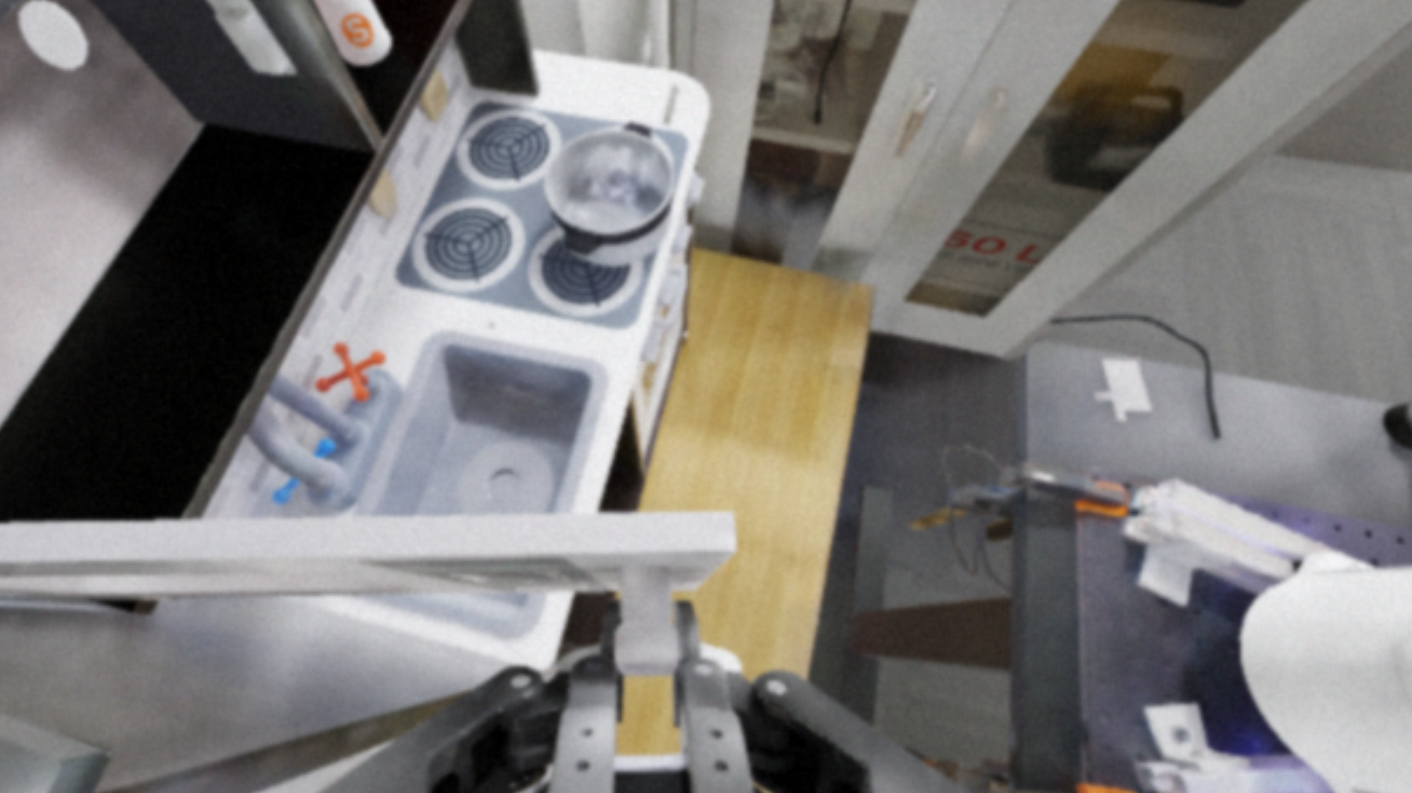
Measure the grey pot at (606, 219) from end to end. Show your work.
Physical size ≈ 13.4 cm
Edges: (591, 131), (635, 262)
Size in the image = √((635 − 591)² + (262 − 131)²) = 138 px
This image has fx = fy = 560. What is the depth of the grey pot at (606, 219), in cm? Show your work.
Distance = focal length × physical size / size in the image = 560 × 13.4 / 138 = 54.4 cm
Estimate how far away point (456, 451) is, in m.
0.58
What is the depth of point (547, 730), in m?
0.14
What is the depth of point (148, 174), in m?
0.34
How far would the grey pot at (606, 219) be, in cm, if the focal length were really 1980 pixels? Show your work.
Distance = focal length × physical size / size in the image = 1980 × 13.4 / 138 = 192.3 cm
